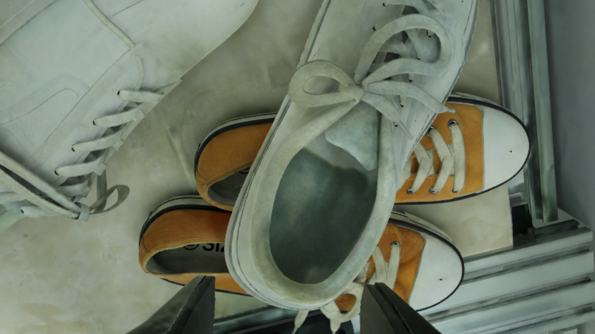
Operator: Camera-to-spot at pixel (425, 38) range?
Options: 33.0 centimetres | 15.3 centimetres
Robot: 33.0 centimetres
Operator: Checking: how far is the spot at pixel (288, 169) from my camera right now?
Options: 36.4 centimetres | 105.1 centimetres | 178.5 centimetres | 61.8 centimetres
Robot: 36.4 centimetres
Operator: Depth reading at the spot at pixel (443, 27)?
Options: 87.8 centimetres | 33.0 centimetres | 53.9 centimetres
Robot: 33.0 centimetres
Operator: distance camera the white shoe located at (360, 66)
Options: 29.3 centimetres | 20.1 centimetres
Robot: 29.3 centimetres
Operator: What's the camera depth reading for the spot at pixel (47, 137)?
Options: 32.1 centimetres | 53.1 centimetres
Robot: 32.1 centimetres
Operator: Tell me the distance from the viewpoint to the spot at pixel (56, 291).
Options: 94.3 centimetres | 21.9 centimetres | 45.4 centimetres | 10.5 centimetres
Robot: 45.4 centimetres
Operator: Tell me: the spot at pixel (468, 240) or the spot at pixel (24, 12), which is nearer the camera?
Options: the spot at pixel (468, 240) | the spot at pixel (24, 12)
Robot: the spot at pixel (24, 12)
